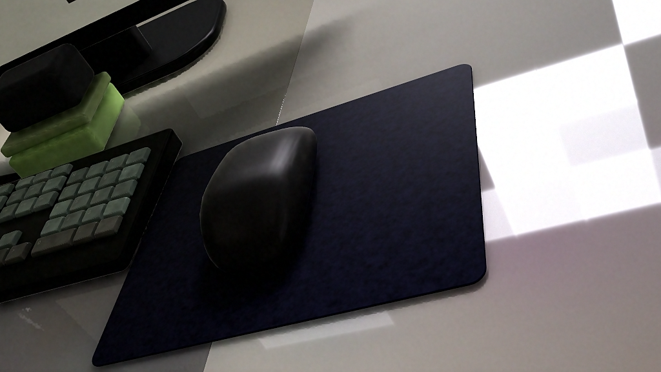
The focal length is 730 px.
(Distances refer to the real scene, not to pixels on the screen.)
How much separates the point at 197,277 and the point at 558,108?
212 mm

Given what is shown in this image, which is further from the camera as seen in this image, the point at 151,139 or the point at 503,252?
the point at 151,139

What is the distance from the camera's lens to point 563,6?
44.3 cm

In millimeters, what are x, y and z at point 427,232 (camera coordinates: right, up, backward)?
(46, -22, -345)

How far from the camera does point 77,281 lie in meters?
0.451

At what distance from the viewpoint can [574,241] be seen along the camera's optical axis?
0.305 m

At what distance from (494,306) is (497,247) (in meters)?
0.033

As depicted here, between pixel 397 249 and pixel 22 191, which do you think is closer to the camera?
pixel 397 249

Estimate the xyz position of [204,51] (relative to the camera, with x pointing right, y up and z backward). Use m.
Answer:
(-0.111, 0.118, -0.642)

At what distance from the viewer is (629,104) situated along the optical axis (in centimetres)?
35.2

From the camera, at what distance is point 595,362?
26.0cm

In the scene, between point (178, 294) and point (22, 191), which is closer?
point (178, 294)

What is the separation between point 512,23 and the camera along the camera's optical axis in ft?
1.491

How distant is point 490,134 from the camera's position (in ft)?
1.256

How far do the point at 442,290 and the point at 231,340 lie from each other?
0.108 meters

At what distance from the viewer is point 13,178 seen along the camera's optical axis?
613mm

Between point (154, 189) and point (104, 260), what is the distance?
2.48 inches
